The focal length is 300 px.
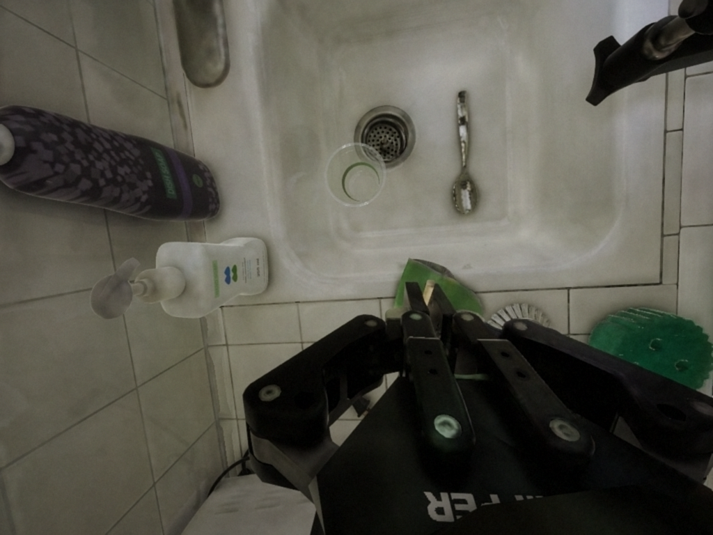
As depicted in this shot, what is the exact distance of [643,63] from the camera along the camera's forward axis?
0.552ft

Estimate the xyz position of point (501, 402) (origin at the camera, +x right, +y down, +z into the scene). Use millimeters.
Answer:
(40, 37, 82)

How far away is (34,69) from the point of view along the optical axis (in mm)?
248

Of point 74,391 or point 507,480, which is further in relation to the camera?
point 74,391

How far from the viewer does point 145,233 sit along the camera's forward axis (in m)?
0.345

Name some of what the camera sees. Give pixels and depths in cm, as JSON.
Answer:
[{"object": "white soap bottle", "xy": [214, 266], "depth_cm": 28.8}, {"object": "clear cup", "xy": [374, 178], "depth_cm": 56.3}, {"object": "purple soap bottle", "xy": [70, 152], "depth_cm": 22.0}, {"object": "metal spoon", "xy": [462, 200], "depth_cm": 53.7}]

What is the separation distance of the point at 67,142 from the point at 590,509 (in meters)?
0.323

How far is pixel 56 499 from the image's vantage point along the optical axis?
24.0 cm

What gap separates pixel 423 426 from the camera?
0.066 meters

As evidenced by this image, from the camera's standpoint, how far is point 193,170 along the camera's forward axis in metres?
0.361

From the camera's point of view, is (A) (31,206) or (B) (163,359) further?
(B) (163,359)

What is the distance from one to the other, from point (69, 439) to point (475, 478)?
1.124 ft

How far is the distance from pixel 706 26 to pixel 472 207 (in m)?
0.397

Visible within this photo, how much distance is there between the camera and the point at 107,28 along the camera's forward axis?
316 millimetres

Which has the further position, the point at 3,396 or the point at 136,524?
the point at 136,524

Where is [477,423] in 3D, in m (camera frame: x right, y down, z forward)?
(0.030, 0.039, 0.075)

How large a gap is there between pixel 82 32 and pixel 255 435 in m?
0.417

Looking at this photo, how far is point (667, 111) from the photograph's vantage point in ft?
1.054
